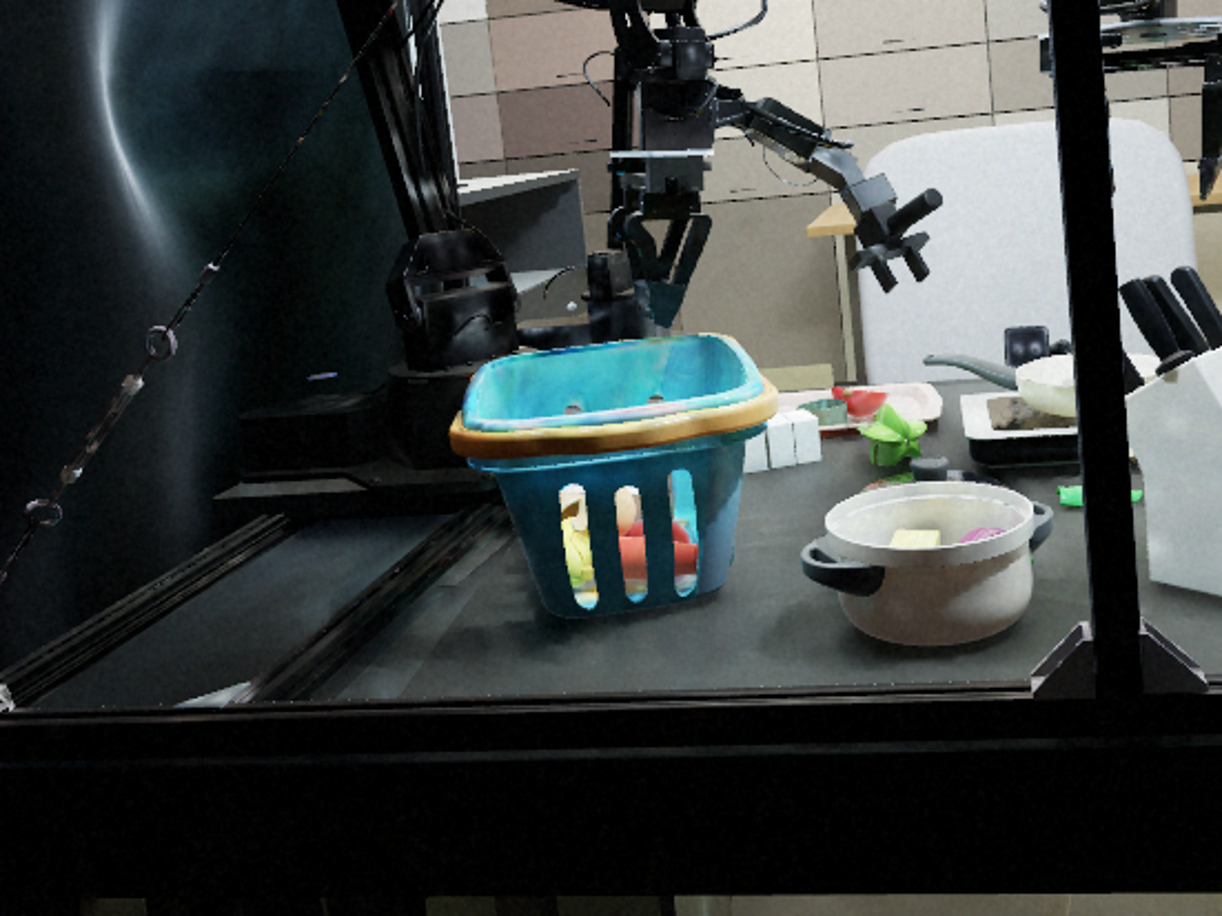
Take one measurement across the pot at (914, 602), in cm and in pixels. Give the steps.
Physical span ≈ 12.4 cm
Opposite edges: (800, 563), (1030, 563)
Span in pixels = 1030 − 800 = 230 px
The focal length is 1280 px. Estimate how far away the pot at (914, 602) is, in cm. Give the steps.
Depth = focal length × physical span ÷ span in pixels = 1280 × 12.4 ÷ 230 = 69.0 cm
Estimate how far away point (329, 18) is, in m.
1.193
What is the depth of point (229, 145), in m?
1.123
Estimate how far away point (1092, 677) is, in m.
0.567
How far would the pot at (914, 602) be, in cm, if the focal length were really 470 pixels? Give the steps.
Depth = focal length × physical span ÷ span in pixels = 470 × 12.4 ÷ 230 = 25.3 cm
